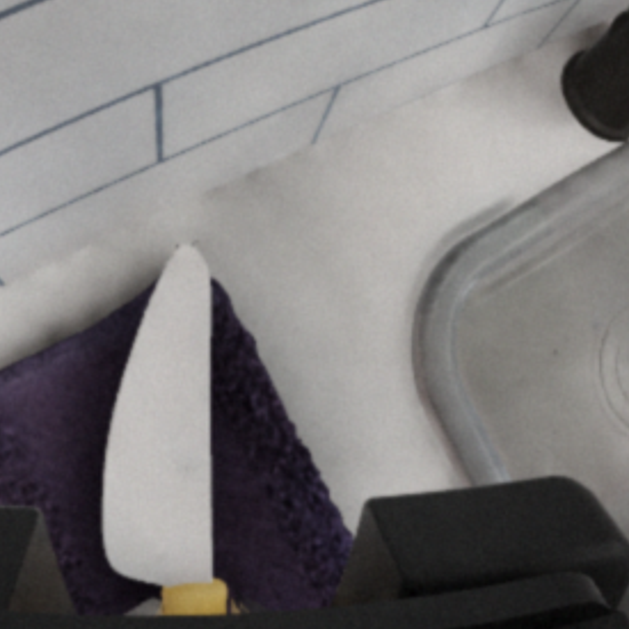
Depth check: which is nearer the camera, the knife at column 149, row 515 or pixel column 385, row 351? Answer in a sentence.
Between the knife at column 149, row 515 and pixel column 385, row 351, the one closer to the camera is the knife at column 149, row 515.
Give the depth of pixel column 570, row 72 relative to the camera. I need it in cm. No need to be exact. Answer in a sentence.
The z-distance from the camera to pixel column 570, row 72 is 22 cm.
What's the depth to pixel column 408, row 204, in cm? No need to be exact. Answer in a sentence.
From the viewpoint of this photo, pixel column 408, row 204 is 21 cm away.
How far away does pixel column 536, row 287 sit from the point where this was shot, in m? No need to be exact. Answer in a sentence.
The camera sees pixel column 536, row 287 at a depth of 0.28 m.
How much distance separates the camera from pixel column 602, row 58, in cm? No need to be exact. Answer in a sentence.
Pixel column 602, row 58 appears at a camera distance of 20 cm.
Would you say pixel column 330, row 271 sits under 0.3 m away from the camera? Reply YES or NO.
YES
